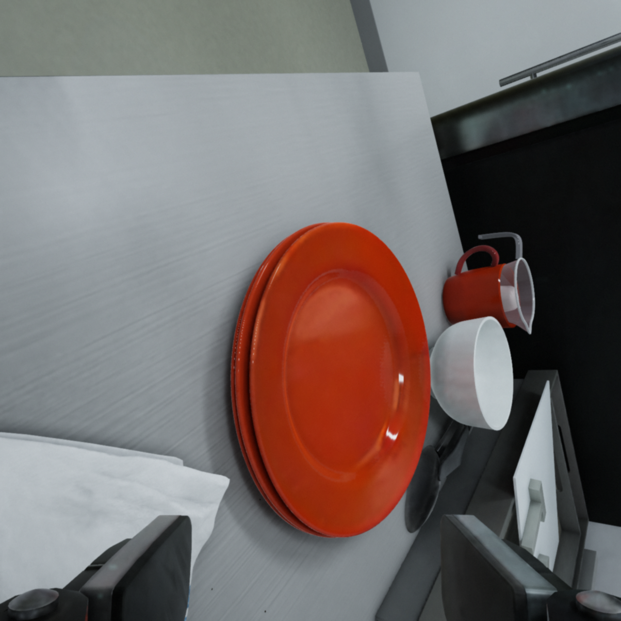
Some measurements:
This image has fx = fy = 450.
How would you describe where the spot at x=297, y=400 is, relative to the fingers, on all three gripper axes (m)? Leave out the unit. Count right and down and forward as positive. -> (-0.011, -0.015, 0.241)
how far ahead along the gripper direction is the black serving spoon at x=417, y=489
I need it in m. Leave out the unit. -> 0.397
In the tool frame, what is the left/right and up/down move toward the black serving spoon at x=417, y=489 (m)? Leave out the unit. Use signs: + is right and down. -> (0.114, 0.091)
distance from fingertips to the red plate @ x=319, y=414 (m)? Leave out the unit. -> 0.261
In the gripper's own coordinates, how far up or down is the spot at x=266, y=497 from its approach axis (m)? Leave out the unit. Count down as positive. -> 0.046
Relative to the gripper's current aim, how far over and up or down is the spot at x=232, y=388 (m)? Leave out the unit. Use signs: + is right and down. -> (-0.052, -0.027)
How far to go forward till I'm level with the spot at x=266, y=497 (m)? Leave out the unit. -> 0.210
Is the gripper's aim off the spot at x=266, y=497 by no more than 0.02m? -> no
